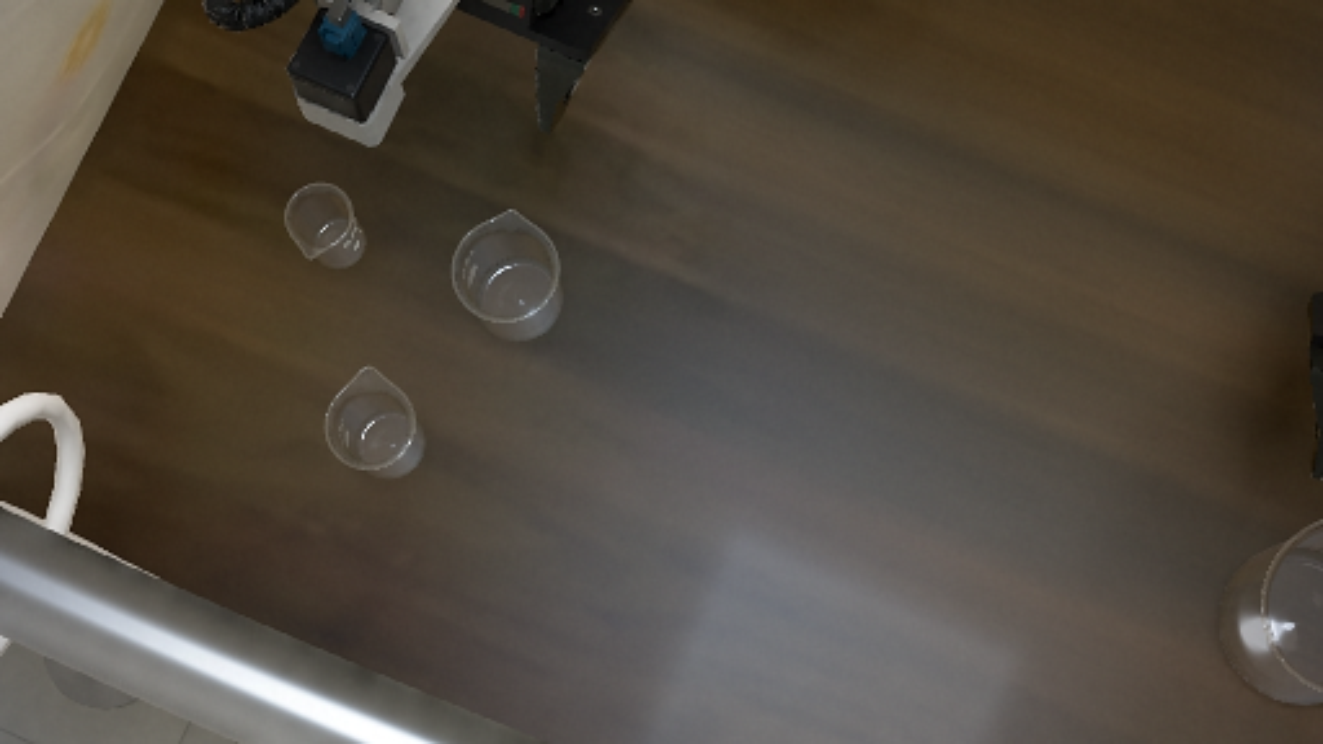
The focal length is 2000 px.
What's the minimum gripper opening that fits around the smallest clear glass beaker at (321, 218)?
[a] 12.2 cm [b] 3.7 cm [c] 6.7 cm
b
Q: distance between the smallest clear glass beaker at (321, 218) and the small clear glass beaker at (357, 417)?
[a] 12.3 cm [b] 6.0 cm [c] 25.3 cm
a
